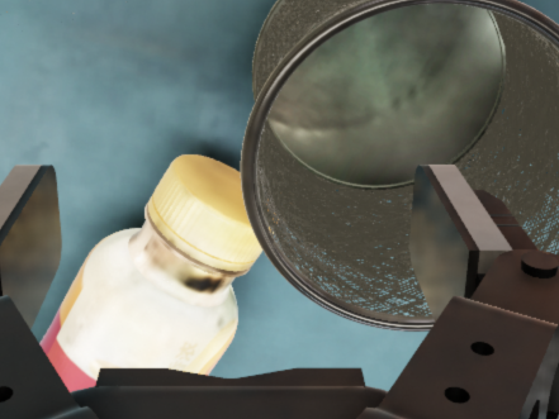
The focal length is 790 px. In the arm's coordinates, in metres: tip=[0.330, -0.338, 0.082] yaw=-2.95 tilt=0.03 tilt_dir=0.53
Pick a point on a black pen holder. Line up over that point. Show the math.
Black pen holder: pixel (369, 89)
Spot straight below the gripper: (246, 56)
Gap right in the picture ≈ 0.042 m
Gap up in the picture ≈ -0.010 m
Picture right, in the arm's axes = (cos(yaw), sin(yaw)) = (cos(-2.95), sin(-2.95)) = (-0.982, -0.190)
Picture up, in the arm's axes = (-sin(yaw), cos(yaw)) = (0.190, -0.982)
Move = gap right * picture right + gap up * picture up = 0.042 * (-0.982, -0.190) + (-0.010) * (0.190, -0.982) = (-0.043, 0.002) m
Goal = tip + move = (0.330, -0.338) + (-0.043, 0.002) = (0.287, -0.336) m
Distance to move = sqrt((-0.043)^2 + 0.002^2) = 0.043 m
Lined up before moving (within 0.02 m)? 0.043 >= 0.02, so no
